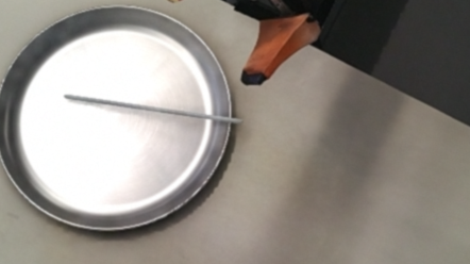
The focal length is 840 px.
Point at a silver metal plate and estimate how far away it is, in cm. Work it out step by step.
Pixel: (102, 166)
Endpoints: (112, 5), (112, 230)
Apparent size = 230 - 5 = 225 px
Physical size ≈ 25.9 cm
Distance = focal length * physical size / apparent size = 840 * 25.9 / 225 = 96.7 cm
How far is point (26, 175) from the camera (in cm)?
90.2
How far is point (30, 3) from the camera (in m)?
0.980
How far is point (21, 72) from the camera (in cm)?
94.1
